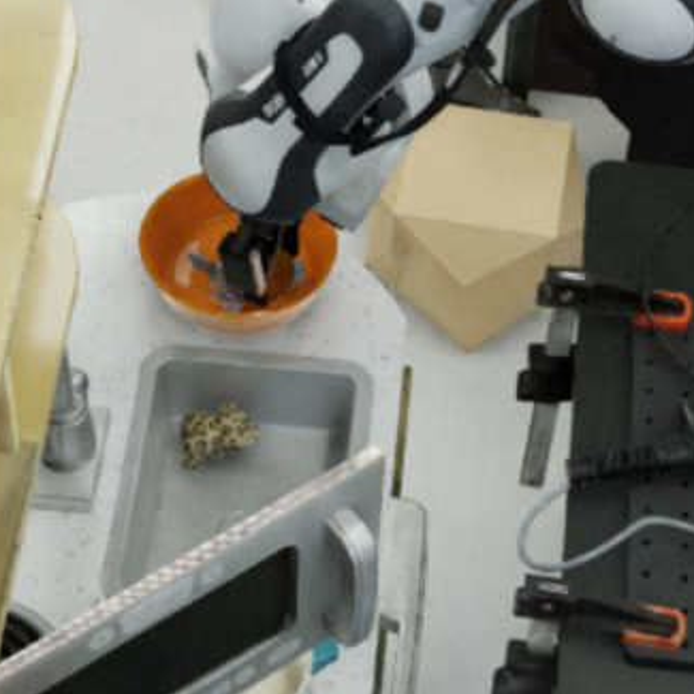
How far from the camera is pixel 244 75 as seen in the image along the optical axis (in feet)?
5.532

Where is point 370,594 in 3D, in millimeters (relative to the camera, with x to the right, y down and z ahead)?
(14, 142, 1359)

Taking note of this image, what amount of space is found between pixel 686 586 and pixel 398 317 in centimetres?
47.9

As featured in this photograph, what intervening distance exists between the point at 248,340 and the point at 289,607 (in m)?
0.536

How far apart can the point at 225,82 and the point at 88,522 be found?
0.350 m

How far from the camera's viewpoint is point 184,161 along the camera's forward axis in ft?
9.221

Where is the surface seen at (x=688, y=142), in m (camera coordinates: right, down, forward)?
(0.370, -0.222, 2.552)

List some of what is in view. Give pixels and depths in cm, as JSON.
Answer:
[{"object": "microwave door", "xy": [210, 592], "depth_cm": 132.5}]

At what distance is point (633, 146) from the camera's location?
8.548 feet

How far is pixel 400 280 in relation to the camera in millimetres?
2655

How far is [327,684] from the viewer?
1.706m

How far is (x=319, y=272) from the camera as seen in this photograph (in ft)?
6.367

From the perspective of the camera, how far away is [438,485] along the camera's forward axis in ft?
8.270

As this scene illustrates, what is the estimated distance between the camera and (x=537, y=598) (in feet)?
4.834
